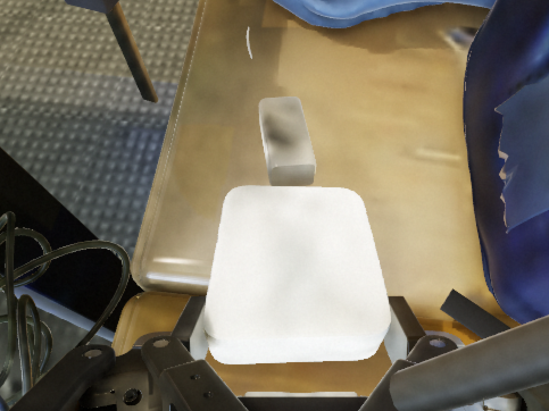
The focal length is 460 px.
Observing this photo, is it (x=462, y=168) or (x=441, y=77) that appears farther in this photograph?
(x=441, y=77)

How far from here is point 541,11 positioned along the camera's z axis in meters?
0.344

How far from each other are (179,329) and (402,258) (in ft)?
0.949

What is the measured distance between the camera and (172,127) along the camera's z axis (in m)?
0.483

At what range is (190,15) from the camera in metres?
1.133

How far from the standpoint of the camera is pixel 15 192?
1.219ft

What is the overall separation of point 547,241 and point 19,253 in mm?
402

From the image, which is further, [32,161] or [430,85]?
[32,161]

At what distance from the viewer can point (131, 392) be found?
140 mm

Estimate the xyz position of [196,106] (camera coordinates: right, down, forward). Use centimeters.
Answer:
(-7.9, -10.1, 47.0)

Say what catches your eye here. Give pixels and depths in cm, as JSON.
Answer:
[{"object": "white power adapter", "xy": [297, 269], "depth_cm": 18.9}]

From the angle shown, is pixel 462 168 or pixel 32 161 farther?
pixel 32 161

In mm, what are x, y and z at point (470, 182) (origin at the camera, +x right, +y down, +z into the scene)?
(179, -21, 418)

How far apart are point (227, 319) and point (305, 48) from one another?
368mm

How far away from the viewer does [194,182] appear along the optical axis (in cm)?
43.8

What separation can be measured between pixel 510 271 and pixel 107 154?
83.0cm

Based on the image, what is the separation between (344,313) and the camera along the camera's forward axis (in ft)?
0.576

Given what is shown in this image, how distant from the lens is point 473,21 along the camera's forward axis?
491 millimetres
